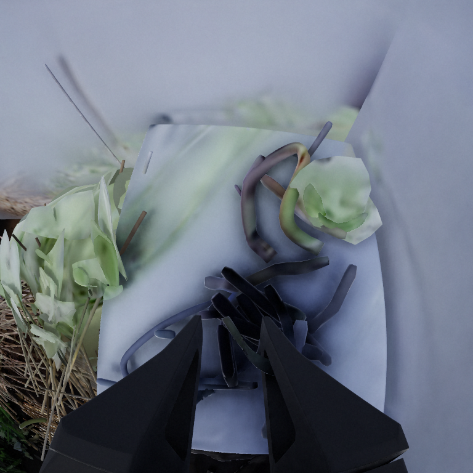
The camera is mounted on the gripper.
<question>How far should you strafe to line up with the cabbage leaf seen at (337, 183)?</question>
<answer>6.5 cm right</answer>
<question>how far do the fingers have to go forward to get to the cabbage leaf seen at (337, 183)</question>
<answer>about 5.9 cm</answer>
